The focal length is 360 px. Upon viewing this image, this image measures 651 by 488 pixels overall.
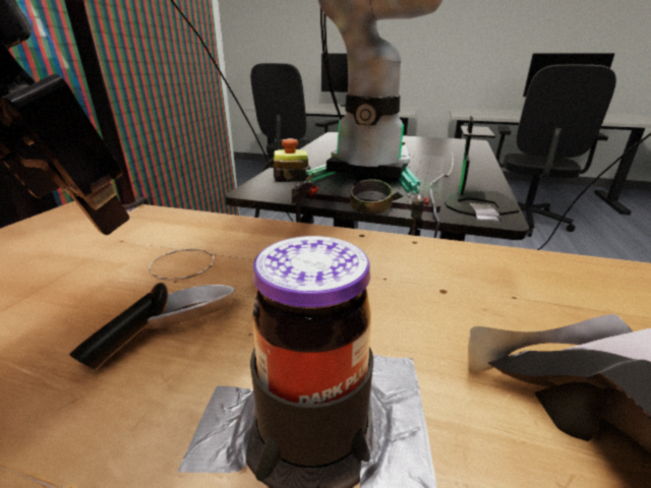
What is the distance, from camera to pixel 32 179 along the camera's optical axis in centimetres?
28.3

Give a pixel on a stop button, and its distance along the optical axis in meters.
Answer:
(288, 164), 0.853 meters

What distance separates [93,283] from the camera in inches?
17.11

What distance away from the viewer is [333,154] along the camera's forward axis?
0.861 m

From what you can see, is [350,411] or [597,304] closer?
[350,411]

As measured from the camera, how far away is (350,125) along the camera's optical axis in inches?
31.05

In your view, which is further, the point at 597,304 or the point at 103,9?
the point at 103,9

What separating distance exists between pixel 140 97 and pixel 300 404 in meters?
1.238

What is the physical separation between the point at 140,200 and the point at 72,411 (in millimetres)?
468

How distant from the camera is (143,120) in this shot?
46.09 inches

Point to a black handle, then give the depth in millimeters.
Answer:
(92, 351), 301 millimeters

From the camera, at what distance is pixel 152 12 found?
115.8 centimetres

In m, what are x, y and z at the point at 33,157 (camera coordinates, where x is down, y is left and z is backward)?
(-0.050, 0.168, -0.208)

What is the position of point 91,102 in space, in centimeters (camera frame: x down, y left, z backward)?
(-38.5, 63.6, -98.1)

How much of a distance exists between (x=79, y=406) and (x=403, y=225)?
1.794ft

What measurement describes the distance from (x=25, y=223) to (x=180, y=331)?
1.450 ft

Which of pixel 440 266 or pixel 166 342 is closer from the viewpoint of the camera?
pixel 166 342

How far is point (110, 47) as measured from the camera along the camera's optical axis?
1.023 meters

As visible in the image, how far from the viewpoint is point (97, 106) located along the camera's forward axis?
1.897 feet
